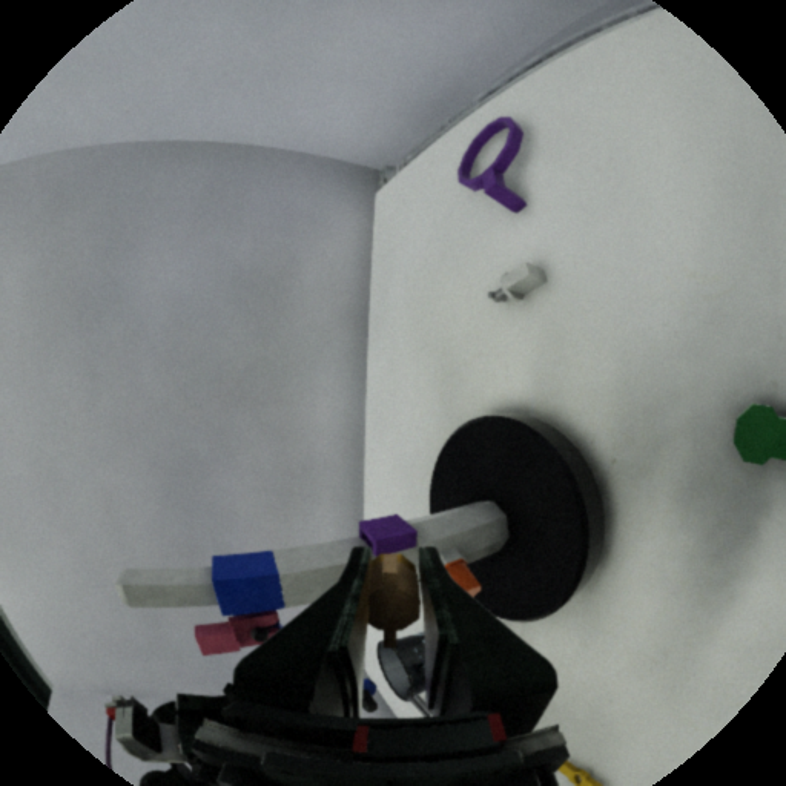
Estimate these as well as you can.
The forward distance from the fingertips along the gripper's pointing direction to the light grey block @ 525,281 is 11.9cm.
For the TCP to aim directly at the slider @ 241,588, the required in-plane correction is 8.5cm to the left and 3.5cm down.
The planar move that aligns the end effector with the light grey block @ 525,281 is 10.6cm to the right and 16.0cm up.
